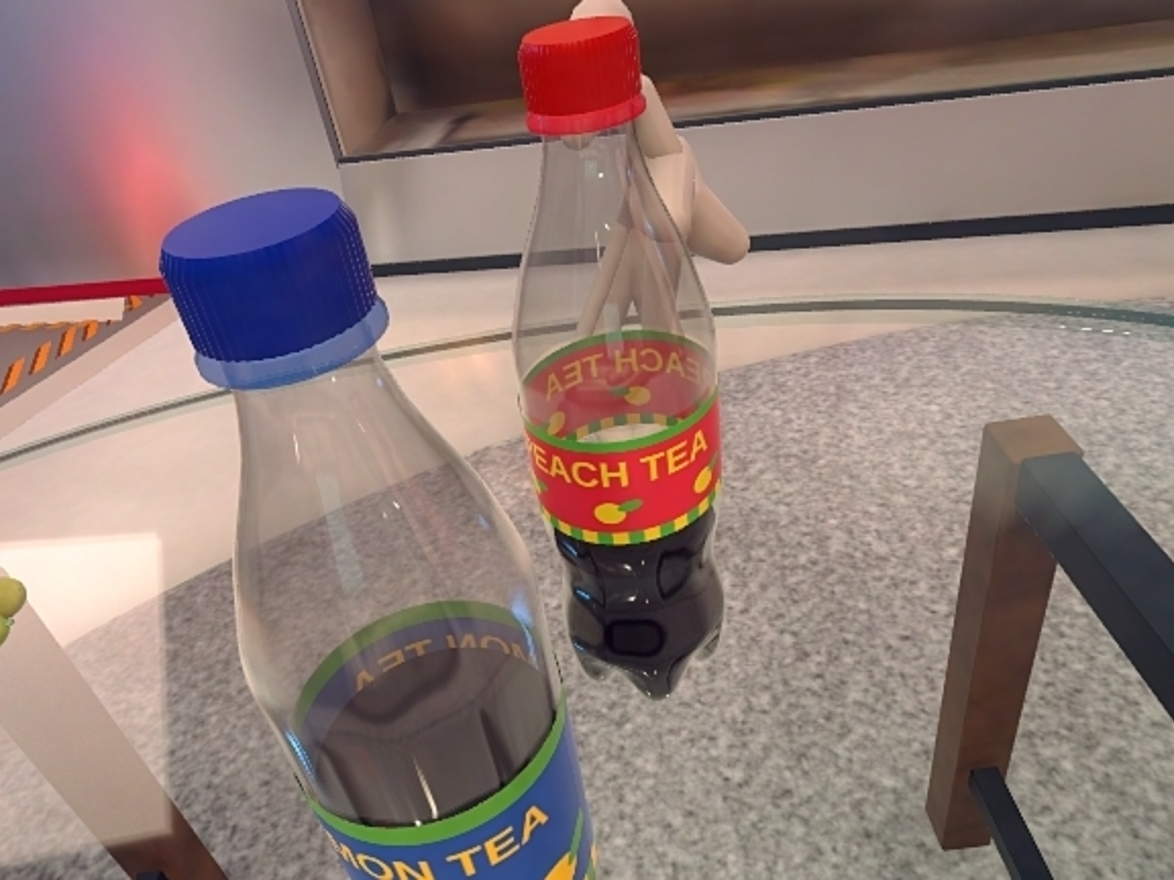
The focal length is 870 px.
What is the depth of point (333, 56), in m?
1.514
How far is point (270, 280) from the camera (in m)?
0.122
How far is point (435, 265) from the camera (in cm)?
165.8
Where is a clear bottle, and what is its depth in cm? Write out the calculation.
Pixel: (600, 398)
Endpoints: (519, 414), (719, 389)
Size in the image = √((719 - 519)² + (414 - 389)²) = 202 px
Real size ≈ 6.0 cm
Distance from the camera = focal length · real size / size in the image = 870 · 6.0 / 202 = 25.8 cm
